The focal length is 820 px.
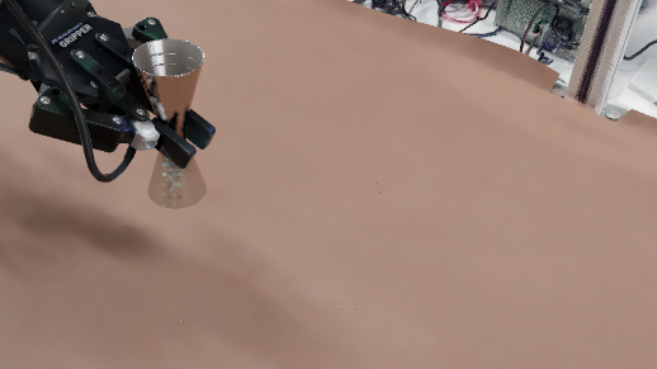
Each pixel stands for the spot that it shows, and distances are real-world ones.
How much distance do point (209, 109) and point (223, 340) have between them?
0.288 meters

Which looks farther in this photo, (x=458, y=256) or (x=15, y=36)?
(x=458, y=256)

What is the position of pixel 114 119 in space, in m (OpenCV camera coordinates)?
(-0.143, -0.043, 0.552)

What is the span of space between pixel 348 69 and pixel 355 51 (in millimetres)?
37

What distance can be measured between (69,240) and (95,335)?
0.345 ft

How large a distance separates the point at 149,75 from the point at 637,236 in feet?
1.464

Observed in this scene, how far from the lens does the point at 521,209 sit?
0.737m

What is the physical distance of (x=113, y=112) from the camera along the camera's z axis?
582 mm

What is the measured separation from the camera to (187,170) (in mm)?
598

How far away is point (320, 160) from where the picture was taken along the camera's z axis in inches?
30.48

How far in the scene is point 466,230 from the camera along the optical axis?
713 millimetres

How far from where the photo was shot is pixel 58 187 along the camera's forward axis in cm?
72.8

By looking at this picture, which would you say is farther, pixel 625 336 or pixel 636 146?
pixel 636 146

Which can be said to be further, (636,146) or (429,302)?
(636,146)

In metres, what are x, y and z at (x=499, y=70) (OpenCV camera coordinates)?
(0.187, -0.125, 0.893)

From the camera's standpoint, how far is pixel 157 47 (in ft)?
1.852

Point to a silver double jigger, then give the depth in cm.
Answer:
(154, 60), 56.6 cm

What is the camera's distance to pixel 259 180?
2.455 ft
